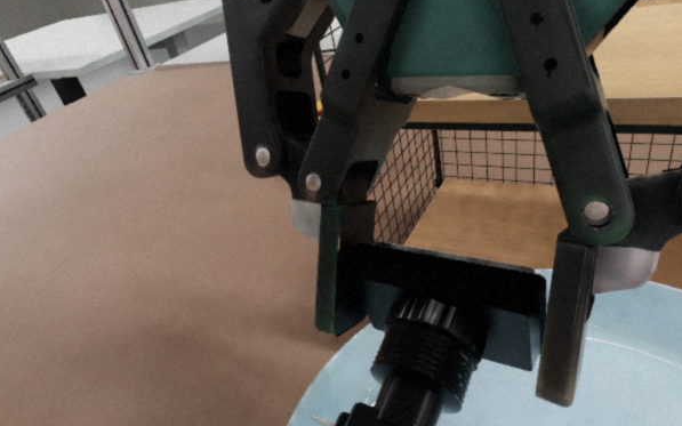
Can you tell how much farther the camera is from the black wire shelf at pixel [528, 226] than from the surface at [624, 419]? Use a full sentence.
Relative to the camera, the black wire shelf at pixel [528, 226] is deeper than the surface at [624, 419] by 19.6 cm.

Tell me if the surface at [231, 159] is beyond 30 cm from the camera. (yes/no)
Yes.

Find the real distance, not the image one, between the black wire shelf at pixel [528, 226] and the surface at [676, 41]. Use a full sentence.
The distance from the black wire shelf at pixel [528, 226] to the surface at [676, 41] is 16.0 cm.

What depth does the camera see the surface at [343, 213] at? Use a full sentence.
The z-distance from the camera to the surface at [343, 213] is 13.2 cm.

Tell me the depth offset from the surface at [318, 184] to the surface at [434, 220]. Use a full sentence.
The camera's distance to the surface at [434, 220] is greater than its distance to the surface at [318, 184] by 26.4 cm.

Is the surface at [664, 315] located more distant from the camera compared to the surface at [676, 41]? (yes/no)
No.

